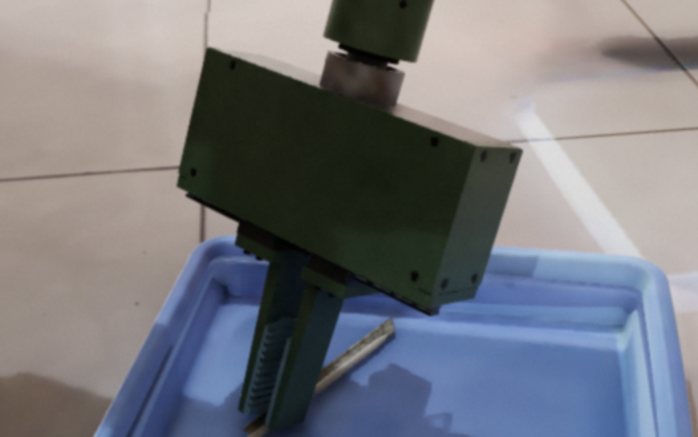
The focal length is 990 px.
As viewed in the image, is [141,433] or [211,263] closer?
[141,433]

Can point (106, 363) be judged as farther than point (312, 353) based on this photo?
Yes

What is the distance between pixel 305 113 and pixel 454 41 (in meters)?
0.488

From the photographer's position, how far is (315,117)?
43.5 centimetres

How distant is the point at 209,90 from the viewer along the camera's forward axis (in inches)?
18.59

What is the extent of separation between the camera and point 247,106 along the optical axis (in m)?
0.458

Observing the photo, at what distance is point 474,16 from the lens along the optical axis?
3.105ft

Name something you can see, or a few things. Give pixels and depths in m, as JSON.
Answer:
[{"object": "blue plastic tray", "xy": [532, 287], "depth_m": 0.537}]

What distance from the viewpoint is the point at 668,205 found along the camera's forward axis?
0.665 m

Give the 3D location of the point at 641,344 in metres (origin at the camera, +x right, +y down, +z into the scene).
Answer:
(0.150, 0.065, 0.501)

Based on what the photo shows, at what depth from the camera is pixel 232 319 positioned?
55.6 cm

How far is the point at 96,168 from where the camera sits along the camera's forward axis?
72.8 cm

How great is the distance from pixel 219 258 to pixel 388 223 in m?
0.179

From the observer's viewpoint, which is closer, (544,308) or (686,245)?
(544,308)

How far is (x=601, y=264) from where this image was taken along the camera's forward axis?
1.743 ft

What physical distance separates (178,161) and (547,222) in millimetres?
274

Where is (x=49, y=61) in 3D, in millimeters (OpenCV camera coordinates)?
(-264, -138, 884)

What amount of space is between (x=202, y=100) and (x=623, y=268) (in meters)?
0.240
